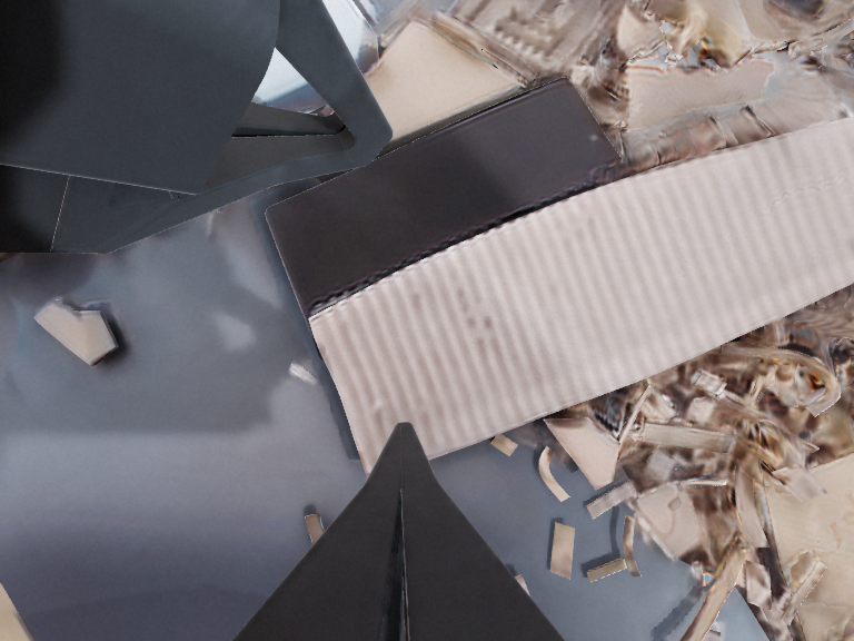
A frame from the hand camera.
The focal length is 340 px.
alignment offset from the tool axis to the flat scrap at (71, 328) = Left 14.6 centimeters, up 1.0 centimeters
the spot at pixel (629, 82) offset left or right of the gripper = Right 12.7 centimeters
lens-to-flat scrap at (71, 328) distance = 15.0 centimeters
tip-to-spot at pixel (289, 98) offset = Left 5.4 centimeters, up 10.3 centimeters, forward 12.1 centimeters
gripper line to the spot at pixel (629, 82), vertical (wrist cam) = Up 11.4 centimeters
